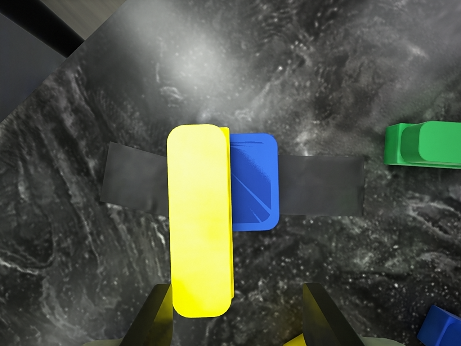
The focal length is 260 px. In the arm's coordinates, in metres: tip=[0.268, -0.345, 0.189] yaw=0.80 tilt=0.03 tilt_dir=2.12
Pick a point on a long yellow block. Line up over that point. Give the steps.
Long yellow block: at (195, 244)
Where the gripper would land: (233, 232)
Gap right in the picture ≈ -0.020 m
Gap up in the picture ≈ 0.017 m (measured parallel to the ground, though from here the point appears below the landing spot)
Picture right, in the arm's axes = (cos(yaw), sin(yaw)) = (cos(0.80), sin(0.80)) = (0.697, 0.717)
Picture up, in the arm's axes = (-sin(yaw), cos(yaw)) = (-0.717, 0.697)
Move = gap right × picture right + gap up × picture up = -0.020 × (0.697, 0.717) + 0.017 × (-0.717, 0.697) = (-0.026, -0.002) m
New position = tip + move = (0.268, -0.345) + (-0.026, -0.002) = (0.242, -0.347) m
Distance to move = √((-0.026)² + (-0.002)²) = 0.026 m
Lined up before the move (within 0.02 m)? 0.026 ≥ 0.02, so no
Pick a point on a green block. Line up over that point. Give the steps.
Green block: at (425, 139)
Where the gripper would land: (233, 232)
Gap right in the picture ≈ 0.133 m
Gap up in the picture ≈ 0.074 m
Picture right, in the arm's axes = (cos(yaw), sin(yaw)) = (cos(0.80), sin(0.80)) = (0.697, 0.717)
Picture up, in the arm's axes = (-sin(yaw), cos(yaw)) = (-0.717, 0.697)
Move = gap right × picture right + gap up × picture up = 0.133 × (0.697, 0.717) + 0.074 × (-0.717, 0.697) = (0.040, 0.147) m
New position = tip + move = (0.268, -0.345) + (0.040, 0.147) = (0.308, -0.198) m
Distance to move = √(0.040² + 0.147²) = 0.152 m
Lined up before the move (within 0.02 m)? 0.152 ≥ 0.02, so no
